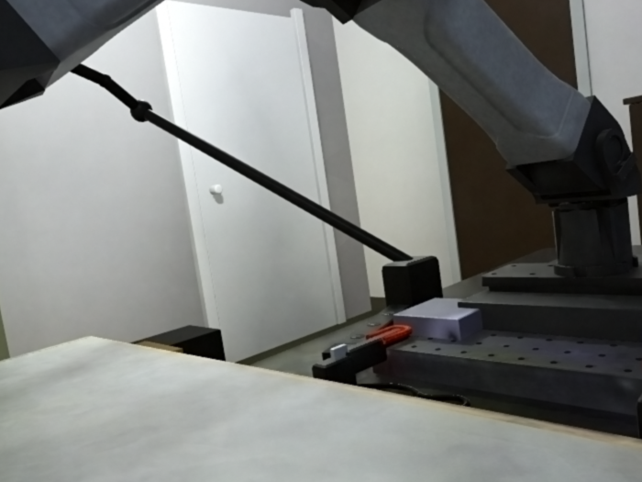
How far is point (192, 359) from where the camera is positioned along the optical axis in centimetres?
57.3

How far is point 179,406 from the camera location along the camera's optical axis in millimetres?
440

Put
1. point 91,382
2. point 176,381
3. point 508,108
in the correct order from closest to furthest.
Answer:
point 508,108
point 176,381
point 91,382

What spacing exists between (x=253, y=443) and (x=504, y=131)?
29.8 cm

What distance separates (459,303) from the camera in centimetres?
53.0

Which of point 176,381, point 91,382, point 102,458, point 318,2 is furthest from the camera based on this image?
point 91,382

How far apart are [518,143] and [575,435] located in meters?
0.24

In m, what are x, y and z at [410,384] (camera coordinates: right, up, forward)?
(0.076, -0.122, 0.480)

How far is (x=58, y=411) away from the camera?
0.47 metres

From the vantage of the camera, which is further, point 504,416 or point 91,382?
point 91,382

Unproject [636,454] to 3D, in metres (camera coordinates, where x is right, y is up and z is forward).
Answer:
(0.154, -0.104, 0.271)

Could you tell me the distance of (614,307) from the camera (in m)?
0.43

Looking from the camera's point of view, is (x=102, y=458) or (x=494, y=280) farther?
(x=494, y=280)

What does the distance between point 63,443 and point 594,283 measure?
17.04 inches

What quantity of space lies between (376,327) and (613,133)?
300 millimetres

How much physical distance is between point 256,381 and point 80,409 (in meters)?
0.14

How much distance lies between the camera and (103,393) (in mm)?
503

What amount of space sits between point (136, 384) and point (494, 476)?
350mm

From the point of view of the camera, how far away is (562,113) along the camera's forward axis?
438 mm

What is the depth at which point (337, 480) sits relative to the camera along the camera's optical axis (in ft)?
0.95

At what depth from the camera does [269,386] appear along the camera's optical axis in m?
0.46

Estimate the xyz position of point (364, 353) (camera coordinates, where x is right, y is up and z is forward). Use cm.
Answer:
(3.8, -9.7, 48.9)

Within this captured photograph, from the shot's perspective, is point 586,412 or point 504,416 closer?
point 504,416
